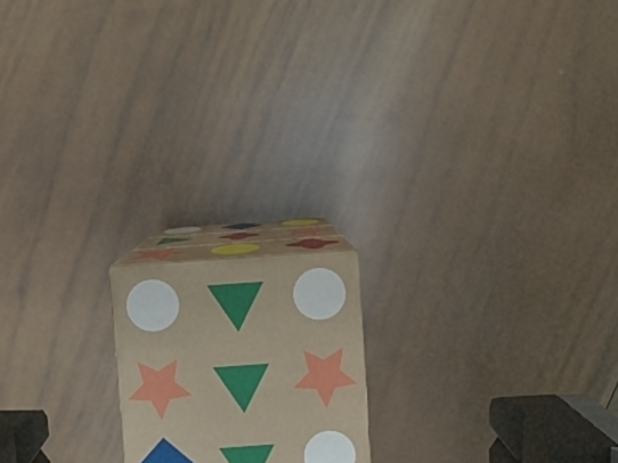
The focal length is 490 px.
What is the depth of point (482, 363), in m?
0.168
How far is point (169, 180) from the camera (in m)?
0.164
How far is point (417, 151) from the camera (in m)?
0.165
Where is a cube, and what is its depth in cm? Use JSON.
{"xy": [203, 380], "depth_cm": 11.0}
